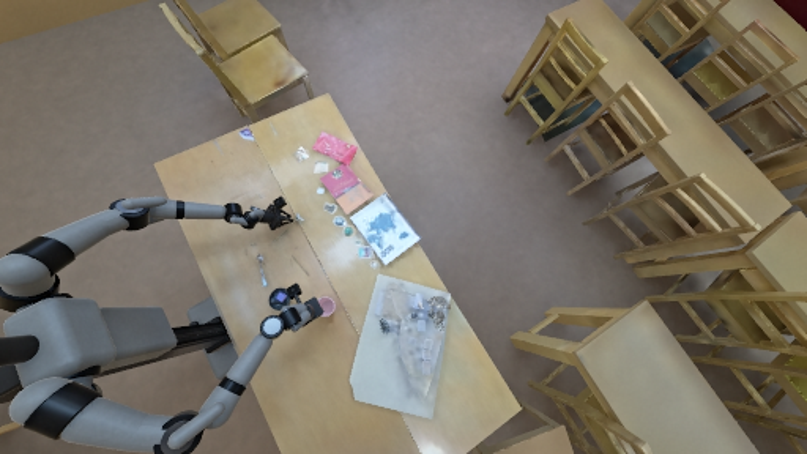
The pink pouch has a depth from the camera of 4.6 ft.
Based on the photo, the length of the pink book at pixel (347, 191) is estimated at 0.7 ft.
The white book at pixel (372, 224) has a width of 0.7 ft.
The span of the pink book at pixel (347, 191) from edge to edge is 0.5 ft.
